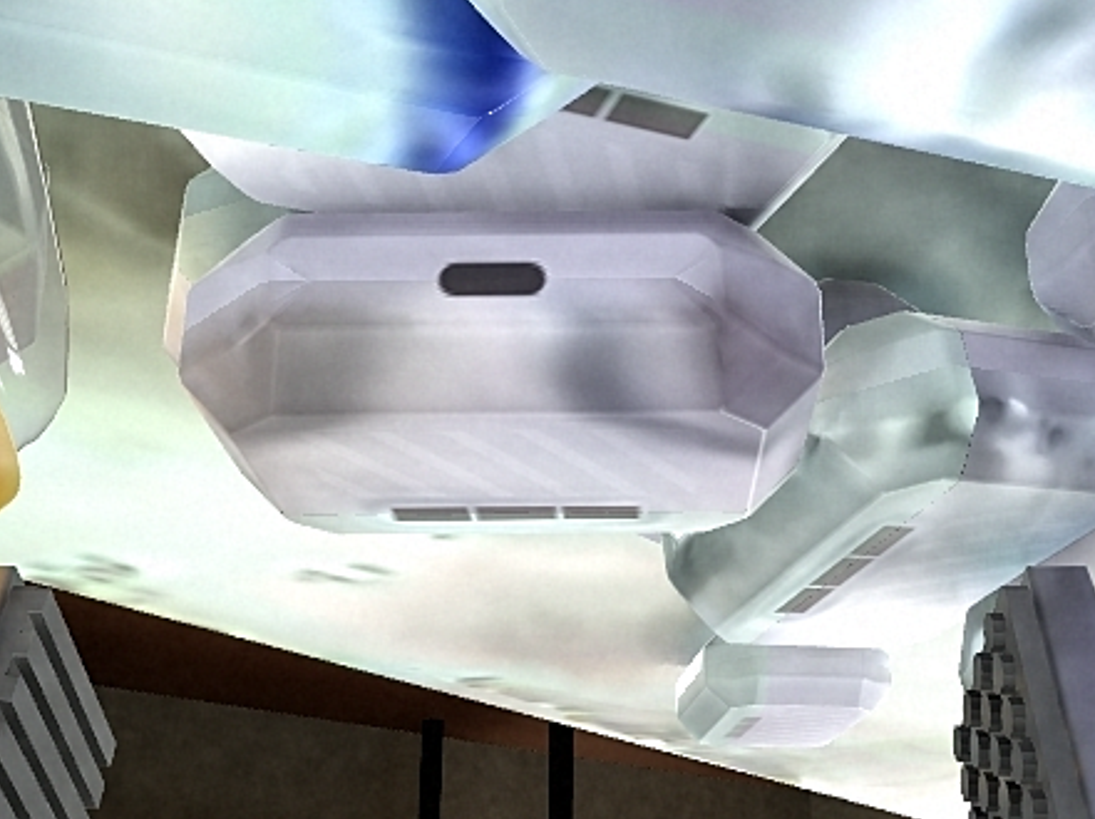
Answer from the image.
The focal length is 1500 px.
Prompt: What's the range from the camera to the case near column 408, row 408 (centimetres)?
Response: about 12.8 centimetres

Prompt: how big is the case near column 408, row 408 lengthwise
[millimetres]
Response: about 57 millimetres

